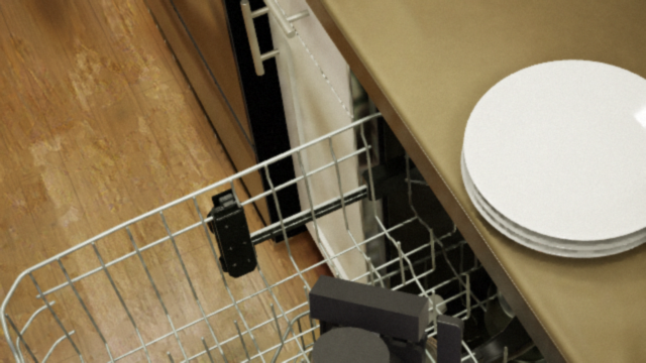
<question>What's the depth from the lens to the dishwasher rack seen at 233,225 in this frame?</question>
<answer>1.3 m</answer>
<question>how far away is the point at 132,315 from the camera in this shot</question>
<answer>2.0 m</answer>
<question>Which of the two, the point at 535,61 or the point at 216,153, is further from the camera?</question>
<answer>the point at 216,153</answer>
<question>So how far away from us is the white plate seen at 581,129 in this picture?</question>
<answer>1.0 m</answer>
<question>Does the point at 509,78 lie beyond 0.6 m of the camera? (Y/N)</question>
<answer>Y</answer>
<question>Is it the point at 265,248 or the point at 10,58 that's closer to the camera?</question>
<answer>the point at 265,248</answer>
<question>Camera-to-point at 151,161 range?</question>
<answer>2.2 m</answer>
